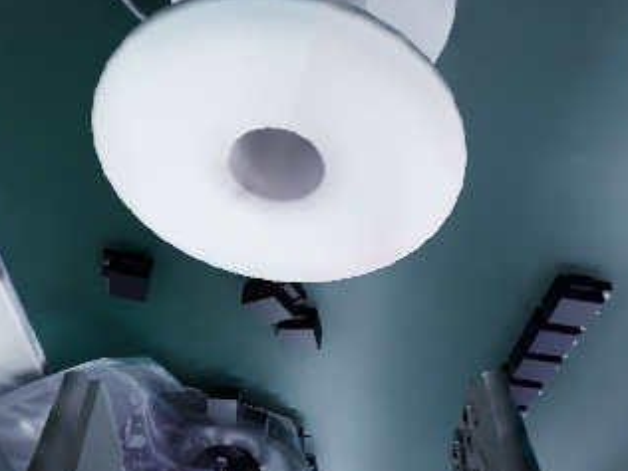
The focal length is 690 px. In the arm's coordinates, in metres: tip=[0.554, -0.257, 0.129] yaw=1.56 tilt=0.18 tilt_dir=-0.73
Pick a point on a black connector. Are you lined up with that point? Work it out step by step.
Black connector: pixel (541, 366)
Going straight down, the gripper lands at: (307, 269)
Offset right in the image ≈ 0.083 m
Offset up in the image ≈ -0.107 m
Image right, in the arm's axes = (cos(yaw), sin(yaw)) = (cos(1.56), sin(1.56)) = (0.011, 1.000)
Image up, in the arm's axes = (-sin(yaw), cos(yaw)) = (-1.000, 0.011)
Move = offset right · image right + offset up · image up = 0.083 · (0.011, 1.000) + (-0.107) · (-1.000, 0.011) = (0.108, 0.082) m
Goal = tip + move = (0.554, -0.257) + (0.108, 0.082) = (0.662, -0.175) m
Distance to move = √(0.108² + 0.082²) = 0.136 m
Lined up (within 0.02 m)? 0.136 ≥ 0.02, so no
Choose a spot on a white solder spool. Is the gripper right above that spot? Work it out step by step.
White solder spool: pixel (297, 48)
Going straight down, the gripper lands at: (307, 269)
Offset right in the image ≈ -0.002 m
Offset up in the image ≈ 0.056 m
Image right, in the arm's axes = (cos(yaw), sin(yaw)) = (cos(1.56), sin(1.56)) = (0.011, 1.000)
Image up, in the arm's axes = (-sin(yaw), cos(yaw)) = (-1.000, 0.011)
Move = offset right · image right + offset up · image up = -0.002 · (0.011, 1.000) + 0.056 · (-1.000, 0.011) = (-0.056, -0.001) m
Goal = tip + move = (0.554, -0.257) + (-0.056, -0.001) = (0.498, -0.258) m
Distance to move = √((-0.056)² + (-0.001)²) = 0.056 m
Lined up (within 0.02 m)? 0.056 ≥ 0.02, so no
